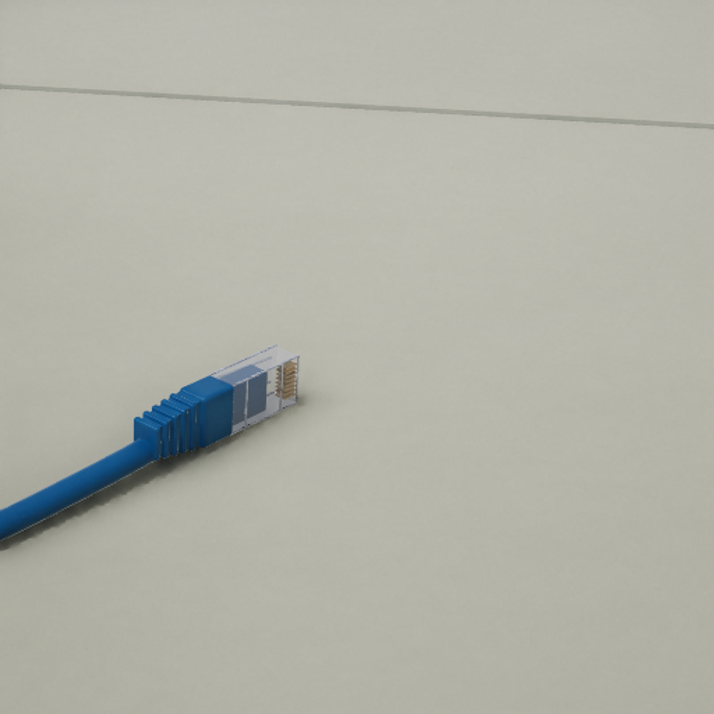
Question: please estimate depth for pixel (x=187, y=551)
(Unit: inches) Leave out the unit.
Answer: 17.6

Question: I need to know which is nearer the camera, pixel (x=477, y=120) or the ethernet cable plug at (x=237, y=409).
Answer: ethernet cable plug at (x=237, y=409)

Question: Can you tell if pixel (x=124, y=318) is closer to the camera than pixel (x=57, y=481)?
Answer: no

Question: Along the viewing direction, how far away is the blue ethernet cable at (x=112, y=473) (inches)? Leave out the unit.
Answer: 18.2

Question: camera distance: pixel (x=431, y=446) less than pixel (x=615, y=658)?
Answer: no

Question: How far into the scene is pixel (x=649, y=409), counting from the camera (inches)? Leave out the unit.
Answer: 19.8

